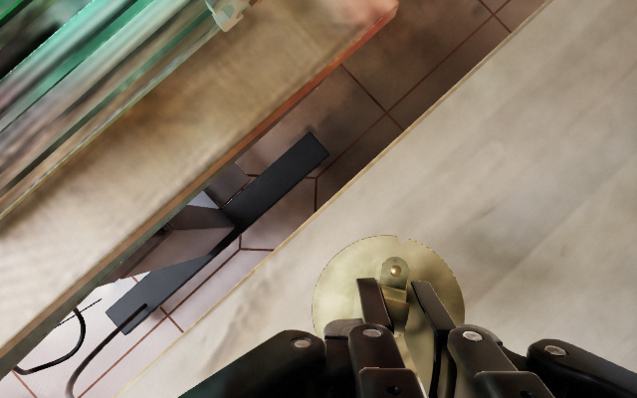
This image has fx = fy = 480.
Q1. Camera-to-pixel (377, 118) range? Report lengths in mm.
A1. 1167 mm.

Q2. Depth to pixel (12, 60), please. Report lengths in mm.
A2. 305 mm.

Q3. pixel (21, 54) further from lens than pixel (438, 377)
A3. Yes.

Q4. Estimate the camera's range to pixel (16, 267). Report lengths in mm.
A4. 304 mm.

